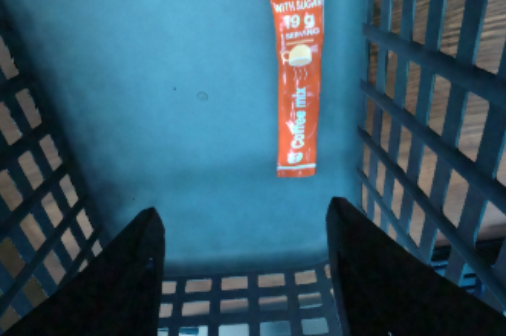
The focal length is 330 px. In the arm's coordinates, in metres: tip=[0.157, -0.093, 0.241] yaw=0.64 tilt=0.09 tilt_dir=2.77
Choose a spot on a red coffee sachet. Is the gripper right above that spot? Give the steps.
Red coffee sachet: pixel (295, 135)
Going straight down, the gripper lands at: (243, 66)
Error right in the picture ≈ 0.040 m
Error up in the picture ≈ -0.051 m
Picture right, in the arm's axes = (cos(yaw), sin(yaw)) = (cos(0.64), sin(0.64)) = (0.802, 0.597)
Picture up, in the arm's axes = (-sin(yaw), cos(yaw)) = (-0.597, 0.802)
Move = error right * picture right + error up * picture up = 0.040 * (0.802, 0.597) + (-0.051) * (-0.597, 0.802) = (0.063, -0.017) m
Target = tip + move = (0.157, -0.093) + (0.063, -0.017) = (0.220, -0.110) m
Length of the move = sqrt(0.063^2 + (-0.017)^2) = 0.065 m
Lined up (within 0.02 m)? 0.065 >= 0.02, so no
